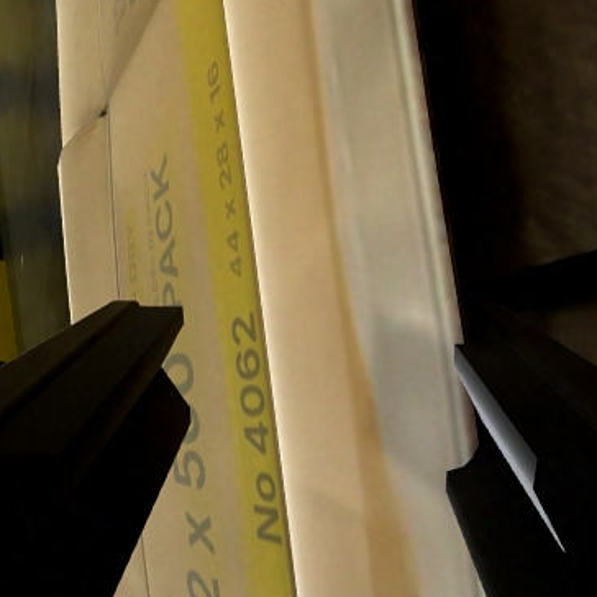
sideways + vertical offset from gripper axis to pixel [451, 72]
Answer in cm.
Right: 3.5 centimeters / up: 5.3 centimeters
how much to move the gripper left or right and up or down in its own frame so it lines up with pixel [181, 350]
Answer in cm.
Left: 6.0 centimeters / down: 5.2 centimeters
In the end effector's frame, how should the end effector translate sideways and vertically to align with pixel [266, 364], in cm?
Left: 1.6 centimeters / down: 3.9 centimeters
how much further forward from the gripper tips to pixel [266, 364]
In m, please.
0.111 meters
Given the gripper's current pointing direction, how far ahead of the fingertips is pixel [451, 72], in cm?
6.7 centimeters
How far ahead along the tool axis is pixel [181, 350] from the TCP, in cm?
17.0 centimeters
